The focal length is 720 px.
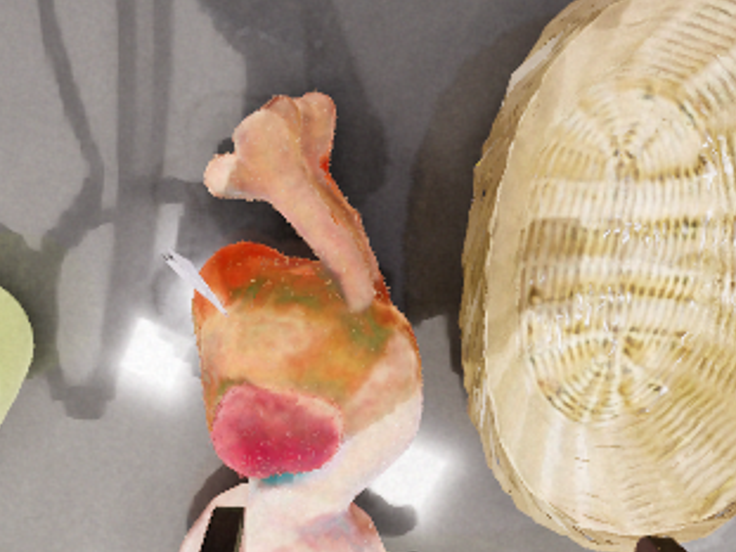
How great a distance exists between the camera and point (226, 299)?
270mm

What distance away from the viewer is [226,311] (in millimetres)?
267

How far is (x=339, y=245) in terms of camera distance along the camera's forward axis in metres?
0.265

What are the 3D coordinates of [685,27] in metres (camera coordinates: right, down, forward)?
(0.114, -0.086, 0.301)

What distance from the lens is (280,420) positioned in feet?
0.821

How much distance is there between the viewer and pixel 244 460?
0.250 m

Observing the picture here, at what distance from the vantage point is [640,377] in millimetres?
347

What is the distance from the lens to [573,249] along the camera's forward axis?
0.335 meters

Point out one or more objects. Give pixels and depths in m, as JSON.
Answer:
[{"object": "wicker basket", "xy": [618, 342], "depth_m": 0.343}]

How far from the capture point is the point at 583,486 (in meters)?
0.318

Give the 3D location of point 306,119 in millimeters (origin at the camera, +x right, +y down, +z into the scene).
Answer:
(-25, -55, 287)
